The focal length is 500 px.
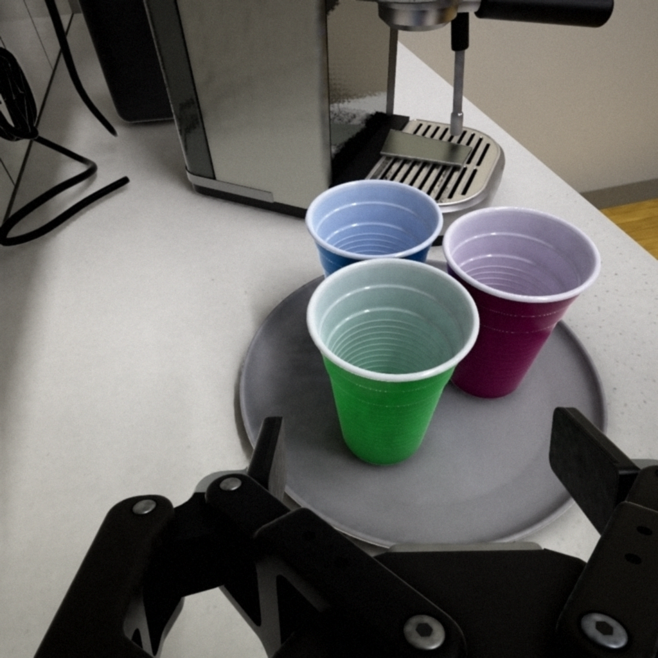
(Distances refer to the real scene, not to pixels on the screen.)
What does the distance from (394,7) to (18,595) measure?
0.483 meters

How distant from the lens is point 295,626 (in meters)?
0.098

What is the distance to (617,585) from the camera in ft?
0.256

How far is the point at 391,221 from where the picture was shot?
1.232ft

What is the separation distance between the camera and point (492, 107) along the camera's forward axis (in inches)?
62.21

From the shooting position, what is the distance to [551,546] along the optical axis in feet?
0.972

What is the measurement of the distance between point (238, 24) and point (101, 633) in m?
0.458

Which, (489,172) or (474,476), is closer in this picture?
(474,476)

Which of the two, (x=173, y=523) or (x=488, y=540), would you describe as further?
(x=488, y=540)

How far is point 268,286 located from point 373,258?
0.609ft

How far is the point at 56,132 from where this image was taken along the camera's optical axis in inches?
28.02

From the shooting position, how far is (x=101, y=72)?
869 mm

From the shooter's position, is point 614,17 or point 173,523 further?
point 614,17

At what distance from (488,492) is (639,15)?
1784 mm

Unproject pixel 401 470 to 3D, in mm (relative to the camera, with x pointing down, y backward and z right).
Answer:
(94, -328, 48)

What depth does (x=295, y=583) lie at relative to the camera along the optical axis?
0.282 feet

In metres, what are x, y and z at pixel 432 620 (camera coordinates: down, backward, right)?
(0.043, -0.072, 0.015)
